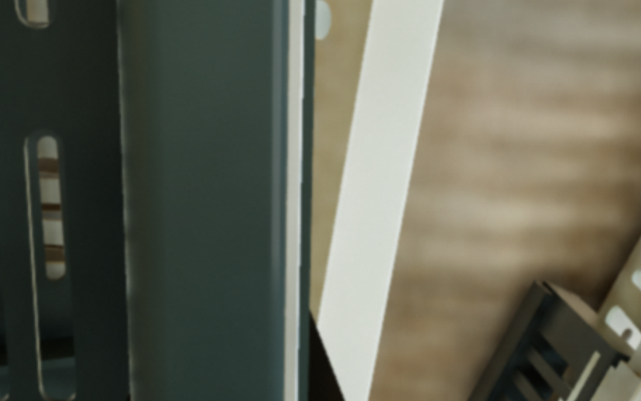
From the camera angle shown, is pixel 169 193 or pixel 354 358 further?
pixel 354 358

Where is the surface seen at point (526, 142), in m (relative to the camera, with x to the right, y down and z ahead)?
(0.070, -0.020, 0.412)

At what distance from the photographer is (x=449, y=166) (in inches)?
16.09

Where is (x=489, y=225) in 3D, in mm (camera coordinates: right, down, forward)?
(59, 9, 418)

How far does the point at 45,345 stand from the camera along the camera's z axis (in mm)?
331

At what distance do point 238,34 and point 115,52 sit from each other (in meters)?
0.071

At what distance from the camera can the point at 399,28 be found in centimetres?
25.6

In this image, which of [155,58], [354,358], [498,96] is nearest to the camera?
[155,58]

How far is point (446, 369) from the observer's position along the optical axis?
432mm

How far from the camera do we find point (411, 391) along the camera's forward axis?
43.1cm

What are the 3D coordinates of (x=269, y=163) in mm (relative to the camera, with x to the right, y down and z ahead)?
(-4, -3, 93)

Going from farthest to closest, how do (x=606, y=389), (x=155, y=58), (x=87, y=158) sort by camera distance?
(x=606, y=389) > (x=87, y=158) > (x=155, y=58)

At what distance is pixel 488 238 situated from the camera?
1.377 feet

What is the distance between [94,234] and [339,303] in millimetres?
114

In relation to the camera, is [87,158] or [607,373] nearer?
[87,158]

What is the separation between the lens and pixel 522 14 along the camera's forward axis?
1.307 ft

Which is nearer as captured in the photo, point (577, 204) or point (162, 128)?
point (162, 128)

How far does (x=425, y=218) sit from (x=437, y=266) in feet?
0.061

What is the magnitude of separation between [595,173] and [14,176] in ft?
0.963

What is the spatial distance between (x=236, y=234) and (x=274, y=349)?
1.1 cm

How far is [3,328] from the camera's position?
0.330 meters

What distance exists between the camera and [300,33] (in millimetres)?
90

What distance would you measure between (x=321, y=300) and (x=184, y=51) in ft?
0.605
